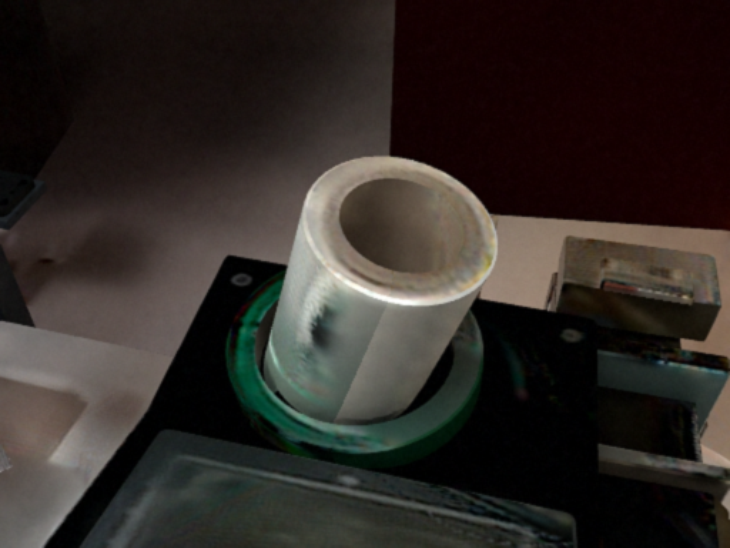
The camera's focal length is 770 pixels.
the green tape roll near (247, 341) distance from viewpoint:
28.3 cm
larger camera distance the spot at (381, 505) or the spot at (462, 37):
the spot at (462, 37)
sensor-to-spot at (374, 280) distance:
21.4 cm
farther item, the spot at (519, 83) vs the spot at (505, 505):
the spot at (519, 83)
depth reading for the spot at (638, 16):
178.8 cm
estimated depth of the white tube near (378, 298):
21.1 cm
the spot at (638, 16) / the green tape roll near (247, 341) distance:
176.4 cm
